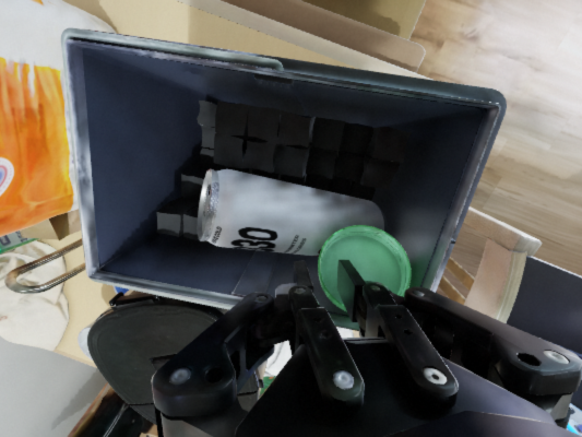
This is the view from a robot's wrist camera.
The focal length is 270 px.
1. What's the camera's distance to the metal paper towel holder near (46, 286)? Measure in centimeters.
26.7 centimeters
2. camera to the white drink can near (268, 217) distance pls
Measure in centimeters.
17.7 centimeters
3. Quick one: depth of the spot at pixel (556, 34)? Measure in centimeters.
100.3 centimeters
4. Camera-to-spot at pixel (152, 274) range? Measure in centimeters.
19.0 centimeters
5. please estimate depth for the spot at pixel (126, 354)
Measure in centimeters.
25.3 centimeters
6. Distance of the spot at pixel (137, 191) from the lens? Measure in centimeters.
20.8 centimeters
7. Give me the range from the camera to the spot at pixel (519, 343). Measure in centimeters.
9.3 centimeters
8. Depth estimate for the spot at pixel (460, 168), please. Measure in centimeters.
14.3 centimeters
